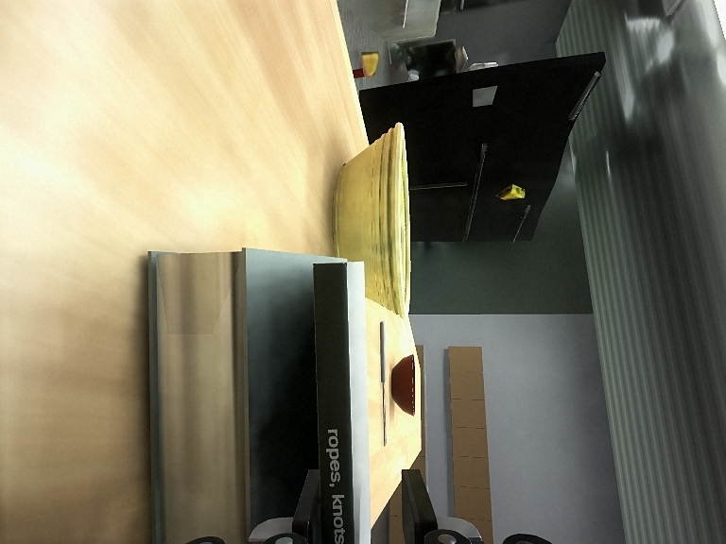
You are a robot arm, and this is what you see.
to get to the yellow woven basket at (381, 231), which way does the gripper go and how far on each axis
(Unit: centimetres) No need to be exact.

right by 2cm, up by 14cm, forward by 16cm

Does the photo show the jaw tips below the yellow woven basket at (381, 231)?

yes

